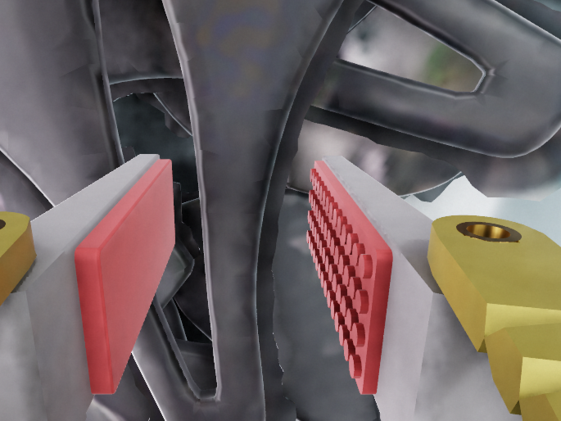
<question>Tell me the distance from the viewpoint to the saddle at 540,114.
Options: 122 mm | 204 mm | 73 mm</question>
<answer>122 mm</answer>
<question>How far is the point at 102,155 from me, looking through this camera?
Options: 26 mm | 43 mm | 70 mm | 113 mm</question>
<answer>113 mm</answer>
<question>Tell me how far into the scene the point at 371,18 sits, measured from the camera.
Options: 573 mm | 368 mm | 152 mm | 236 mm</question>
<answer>152 mm</answer>
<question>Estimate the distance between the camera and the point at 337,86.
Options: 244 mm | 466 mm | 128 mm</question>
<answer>128 mm</answer>
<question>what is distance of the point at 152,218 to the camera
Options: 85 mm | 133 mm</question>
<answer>85 mm</answer>
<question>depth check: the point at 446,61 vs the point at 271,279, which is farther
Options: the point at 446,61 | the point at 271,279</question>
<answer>the point at 446,61</answer>
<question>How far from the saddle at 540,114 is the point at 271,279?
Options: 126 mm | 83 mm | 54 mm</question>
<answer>83 mm</answer>
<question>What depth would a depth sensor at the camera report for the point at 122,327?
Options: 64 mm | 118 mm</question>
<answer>64 mm</answer>
